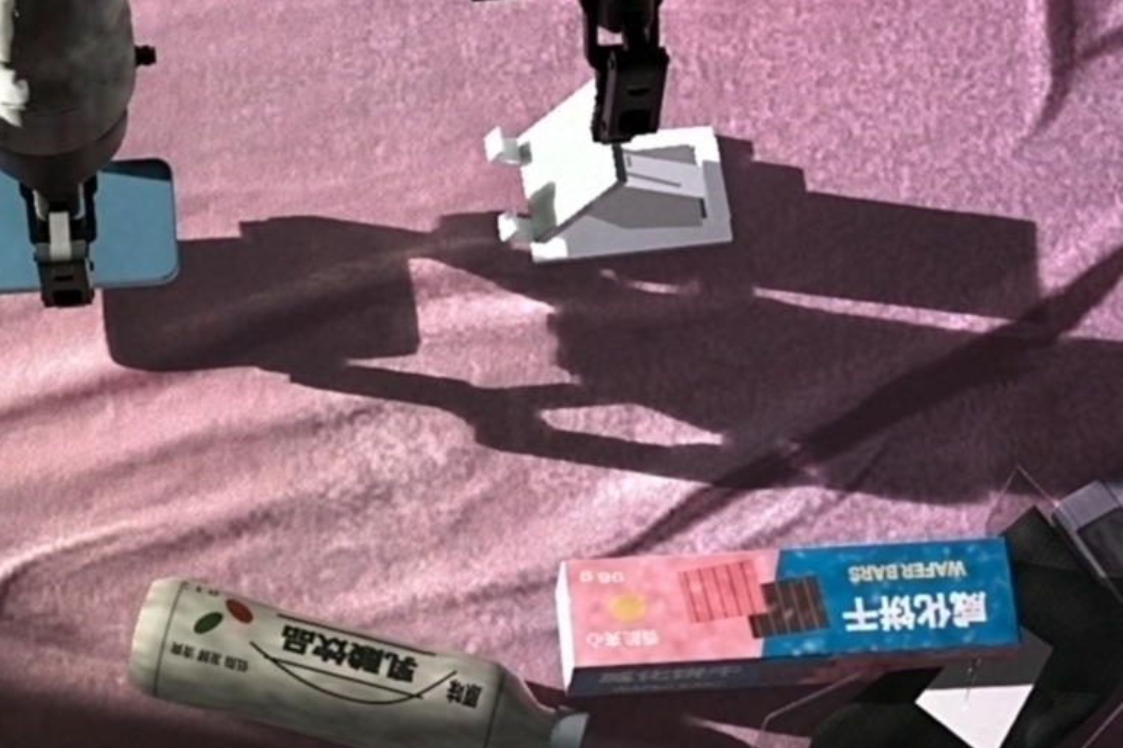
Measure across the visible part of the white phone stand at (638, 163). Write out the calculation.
Real size ≈ 10.5 cm
Endpoints: (523, 177), (718, 155)
Size in the image = √((718 − 523)² + (177 − 155)²) = 196 px
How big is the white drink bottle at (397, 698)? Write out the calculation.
Real size ≈ 21.0 cm
Endpoints: (135, 630), (550, 738)
Size in the image = √((550 − 135)² + (738 − 630)²) = 429 px
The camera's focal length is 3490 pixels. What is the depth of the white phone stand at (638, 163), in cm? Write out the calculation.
Depth = focal length × real size / size in the image = 3490 × 10.5 / 196 = 187.0 cm
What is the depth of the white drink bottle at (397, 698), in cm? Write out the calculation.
Depth = focal length × real size / size in the image = 3490 × 21.0 / 429 = 170.8 cm
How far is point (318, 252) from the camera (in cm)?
186.3
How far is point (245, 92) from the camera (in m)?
1.90
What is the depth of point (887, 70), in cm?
190.1
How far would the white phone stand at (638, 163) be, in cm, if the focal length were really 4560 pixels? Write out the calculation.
Depth = focal length × real size / size in the image = 4560 × 10.5 / 196 = 244.3 cm
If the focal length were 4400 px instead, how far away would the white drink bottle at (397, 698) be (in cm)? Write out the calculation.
Depth = focal length × real size / size in the image = 4400 × 21.0 / 429 = 215.4 cm
